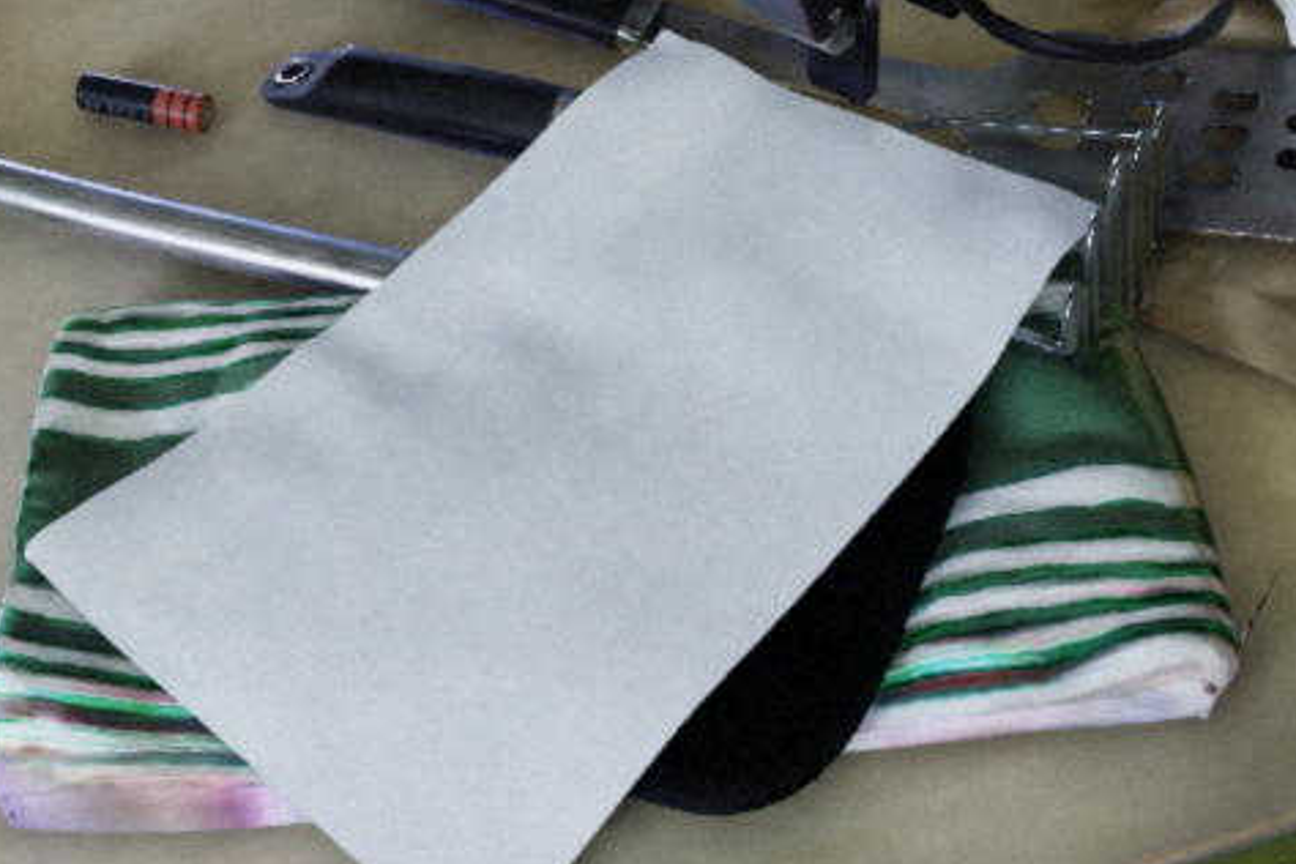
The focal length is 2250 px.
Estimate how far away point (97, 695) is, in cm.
59.4
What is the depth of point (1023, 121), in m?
0.75
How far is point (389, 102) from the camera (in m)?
0.76
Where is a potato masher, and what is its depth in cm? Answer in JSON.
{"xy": [507, 129], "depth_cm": 74.3}
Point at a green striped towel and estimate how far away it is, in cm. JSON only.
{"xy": [1056, 632], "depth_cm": 58.9}
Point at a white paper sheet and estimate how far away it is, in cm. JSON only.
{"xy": [728, 389], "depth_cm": 64.5}
